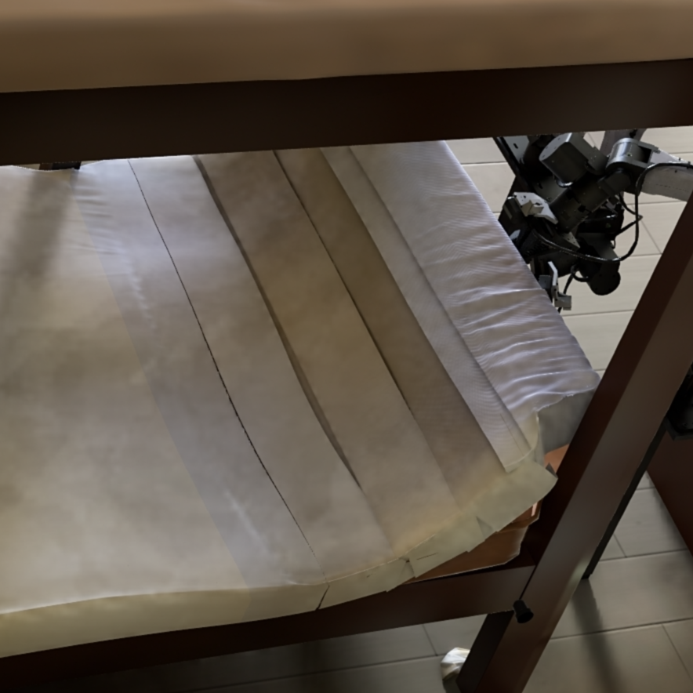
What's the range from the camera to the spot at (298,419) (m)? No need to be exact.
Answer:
~4.0m
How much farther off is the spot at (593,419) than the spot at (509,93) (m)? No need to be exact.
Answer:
~0.7m
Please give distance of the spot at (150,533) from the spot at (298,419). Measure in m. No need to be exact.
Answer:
~0.4m
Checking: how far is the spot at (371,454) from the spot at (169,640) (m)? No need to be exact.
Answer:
~0.4m
